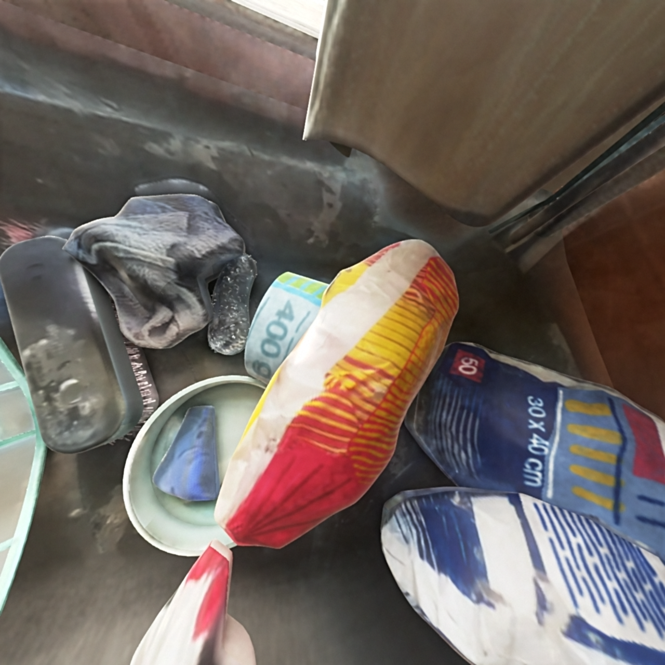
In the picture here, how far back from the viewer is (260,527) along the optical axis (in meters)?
0.123

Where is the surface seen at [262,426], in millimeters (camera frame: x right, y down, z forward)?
(-43, 57, 121)

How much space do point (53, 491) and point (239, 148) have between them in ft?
1.165

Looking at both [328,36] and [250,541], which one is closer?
[328,36]

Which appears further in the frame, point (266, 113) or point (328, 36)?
point (266, 113)

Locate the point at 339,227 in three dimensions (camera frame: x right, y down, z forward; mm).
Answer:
(9, -135, 257)

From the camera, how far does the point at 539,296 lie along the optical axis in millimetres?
284

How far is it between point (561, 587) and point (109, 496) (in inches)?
14.19

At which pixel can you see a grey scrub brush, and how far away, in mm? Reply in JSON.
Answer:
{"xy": [92, 364], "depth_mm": 157}

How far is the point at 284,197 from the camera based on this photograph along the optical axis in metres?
0.222

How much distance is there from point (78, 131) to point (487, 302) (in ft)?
1.536

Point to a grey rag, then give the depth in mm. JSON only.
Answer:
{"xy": [154, 254], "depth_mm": 169}

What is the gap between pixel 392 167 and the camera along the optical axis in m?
0.108

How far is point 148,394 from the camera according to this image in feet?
0.608

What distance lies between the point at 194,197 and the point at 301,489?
0.859ft

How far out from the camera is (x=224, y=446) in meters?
0.183

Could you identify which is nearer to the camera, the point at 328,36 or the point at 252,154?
the point at 328,36

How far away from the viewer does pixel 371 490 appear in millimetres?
247

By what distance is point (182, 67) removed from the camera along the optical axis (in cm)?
16.0
